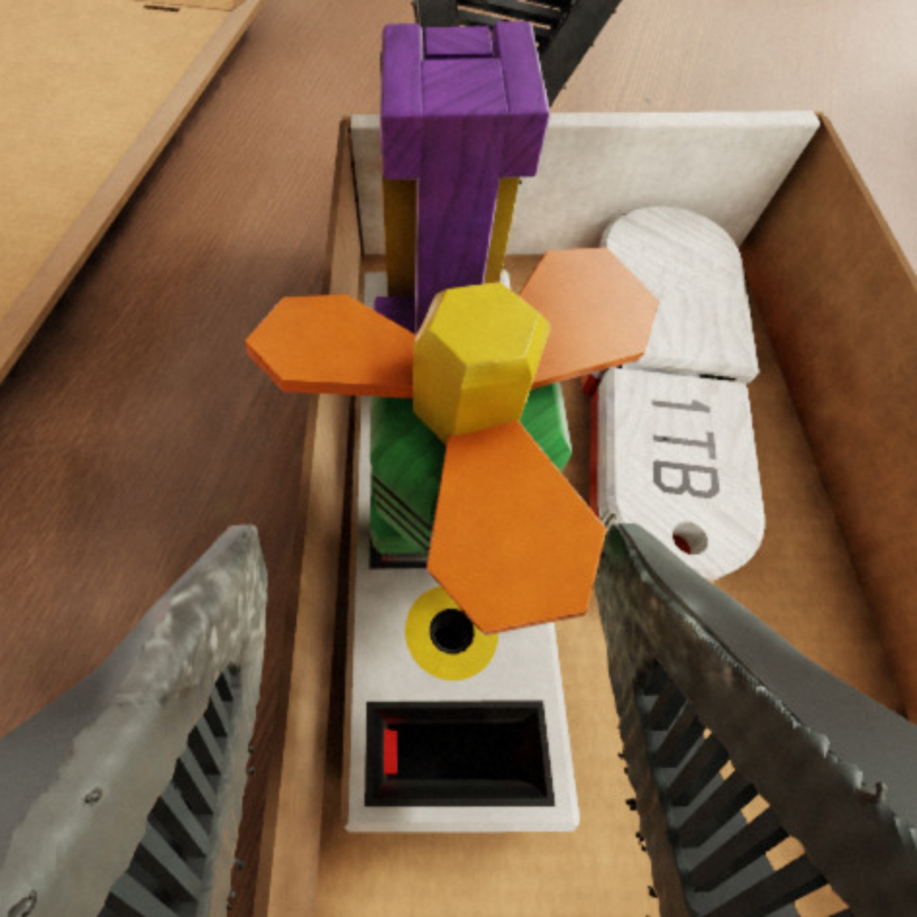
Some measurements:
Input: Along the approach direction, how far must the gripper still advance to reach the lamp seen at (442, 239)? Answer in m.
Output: 0.060
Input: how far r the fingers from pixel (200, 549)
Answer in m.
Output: 0.119
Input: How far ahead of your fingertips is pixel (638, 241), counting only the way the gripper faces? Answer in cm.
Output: 15.2
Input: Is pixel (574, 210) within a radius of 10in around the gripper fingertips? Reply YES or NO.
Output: YES
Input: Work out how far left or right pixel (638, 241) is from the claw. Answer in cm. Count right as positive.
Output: 8.6
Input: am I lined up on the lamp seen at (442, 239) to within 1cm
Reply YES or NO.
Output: NO
